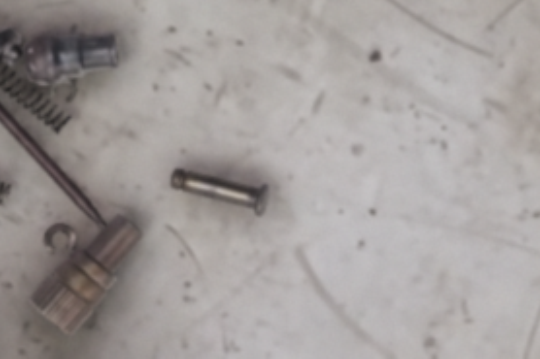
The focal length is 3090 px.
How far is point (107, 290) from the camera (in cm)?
80.7
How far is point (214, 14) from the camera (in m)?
0.82
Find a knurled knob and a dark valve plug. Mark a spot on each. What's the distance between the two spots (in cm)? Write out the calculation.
Knurled knob: pixel (55, 295), depth ≈ 79.4 cm
Dark valve plug: pixel (53, 59), depth ≈ 80.2 cm
Gap in the image plane ≈ 6.1 cm
Depth gap = 80.2 − 79.4 = 0.8 cm
Distance = √(gap in the image plane² + depth gap²) = √(6.1² + 0.8²) = 6.2 cm
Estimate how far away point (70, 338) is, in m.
0.81
